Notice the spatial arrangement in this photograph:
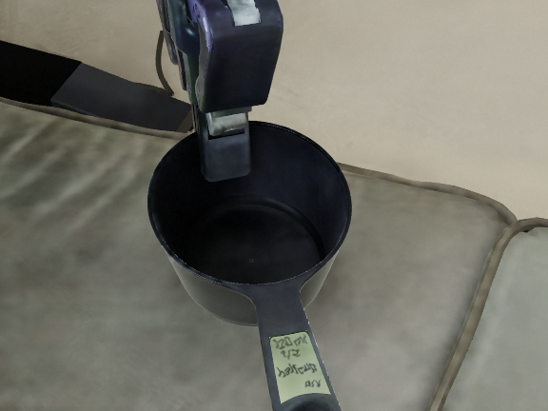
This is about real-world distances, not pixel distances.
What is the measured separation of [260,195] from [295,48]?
0.846 m

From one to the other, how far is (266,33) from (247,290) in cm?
9.2

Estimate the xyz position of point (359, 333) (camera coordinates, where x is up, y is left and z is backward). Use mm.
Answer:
(-57, -38, -414)

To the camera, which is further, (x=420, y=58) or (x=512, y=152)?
(x=420, y=58)

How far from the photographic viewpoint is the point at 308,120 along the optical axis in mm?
1154

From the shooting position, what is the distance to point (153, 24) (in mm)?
1290

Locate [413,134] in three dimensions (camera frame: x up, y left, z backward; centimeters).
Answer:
(8.6, -17.0, -113.2)

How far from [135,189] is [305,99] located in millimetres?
696

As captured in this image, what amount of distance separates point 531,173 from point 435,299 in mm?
702

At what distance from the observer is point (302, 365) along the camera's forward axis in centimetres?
31.9

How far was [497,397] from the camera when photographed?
37.0 cm

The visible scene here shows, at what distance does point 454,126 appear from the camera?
1.140 metres

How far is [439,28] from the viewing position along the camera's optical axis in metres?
1.268

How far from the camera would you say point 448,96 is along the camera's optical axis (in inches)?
46.28

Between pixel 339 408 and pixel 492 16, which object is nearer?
pixel 339 408

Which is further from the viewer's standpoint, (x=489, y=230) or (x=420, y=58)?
(x=420, y=58)

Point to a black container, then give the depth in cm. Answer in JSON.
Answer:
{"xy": [247, 229], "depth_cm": 41.6}

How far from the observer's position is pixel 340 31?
4.160 ft
